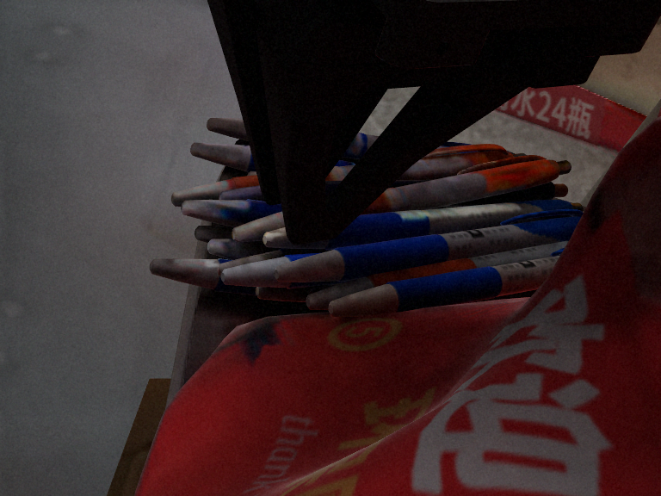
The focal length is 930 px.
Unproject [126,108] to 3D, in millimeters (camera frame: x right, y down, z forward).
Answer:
(-228, -156, 1045)

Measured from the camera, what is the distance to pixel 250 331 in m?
0.264

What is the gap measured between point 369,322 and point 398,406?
0.140 feet

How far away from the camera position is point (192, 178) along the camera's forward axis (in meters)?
1.011

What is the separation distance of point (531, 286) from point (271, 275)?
0.283 ft

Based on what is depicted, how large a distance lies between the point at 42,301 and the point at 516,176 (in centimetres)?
62.8

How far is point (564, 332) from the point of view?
0.188m

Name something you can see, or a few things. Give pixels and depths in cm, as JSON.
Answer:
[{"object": "blue pen", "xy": [427, 252], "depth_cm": 29.0}]

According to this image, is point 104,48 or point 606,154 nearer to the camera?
point 104,48

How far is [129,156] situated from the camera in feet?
3.291

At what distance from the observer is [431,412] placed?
17.5 cm

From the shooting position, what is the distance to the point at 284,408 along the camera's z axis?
0.234 m

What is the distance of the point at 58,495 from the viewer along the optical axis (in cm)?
75.5

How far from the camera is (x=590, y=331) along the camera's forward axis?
0.186 metres

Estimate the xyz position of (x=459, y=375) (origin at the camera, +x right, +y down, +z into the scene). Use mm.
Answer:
(30, 29, 215)

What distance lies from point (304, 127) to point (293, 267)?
0.078 metres

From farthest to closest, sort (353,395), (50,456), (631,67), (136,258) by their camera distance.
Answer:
(631,67) → (136,258) → (50,456) → (353,395)

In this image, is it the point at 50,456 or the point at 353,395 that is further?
the point at 50,456
